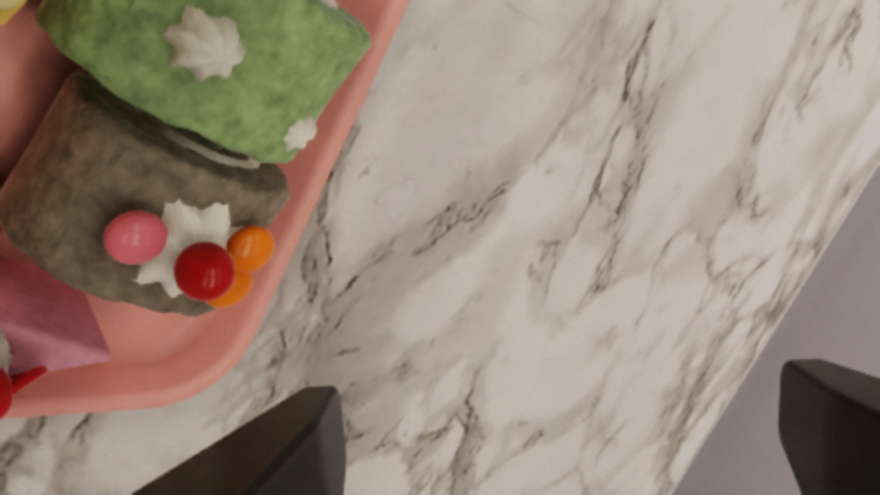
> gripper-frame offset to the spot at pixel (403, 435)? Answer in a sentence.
In gripper coordinates, the offset from the fingertips to the spot at pixel (403, 435) is 3.3 centimeters left, 12.9 centimeters down and 22.6 centimeters forward.
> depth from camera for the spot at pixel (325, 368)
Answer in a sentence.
Looking through the camera, the spot at pixel (325, 368) is about 31.2 centimeters away.
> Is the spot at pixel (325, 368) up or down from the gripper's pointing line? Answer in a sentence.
In the tool frame, pointing straight at the spot at pixel (325, 368) requires the gripper to move down.
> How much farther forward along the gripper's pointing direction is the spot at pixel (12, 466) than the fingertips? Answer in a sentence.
Along where the gripper points, the separation between its tips and the spot at pixel (12, 466) is 12.5 centimeters.
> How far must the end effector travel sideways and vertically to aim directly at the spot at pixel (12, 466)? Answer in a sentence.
To center the spot at pixel (12, 466) on the tool axis, the gripper moves 13.8 centimeters left and 8.4 centimeters down.
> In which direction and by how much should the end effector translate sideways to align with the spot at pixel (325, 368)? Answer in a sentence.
To be in line with the spot at pixel (325, 368), the fingertips should slide 5.7 centimeters left.
